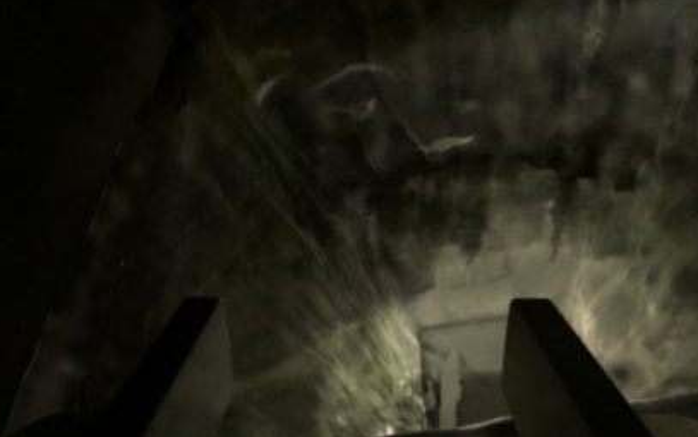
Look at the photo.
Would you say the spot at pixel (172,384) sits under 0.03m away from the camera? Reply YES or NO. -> NO
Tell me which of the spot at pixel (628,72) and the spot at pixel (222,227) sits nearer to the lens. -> the spot at pixel (222,227)
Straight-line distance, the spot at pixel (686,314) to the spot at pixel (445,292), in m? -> 0.371m
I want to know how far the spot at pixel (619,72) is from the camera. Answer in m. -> 0.353m
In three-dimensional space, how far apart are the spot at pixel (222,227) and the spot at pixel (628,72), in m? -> 0.321m
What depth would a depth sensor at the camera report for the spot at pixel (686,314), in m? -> 0.364m
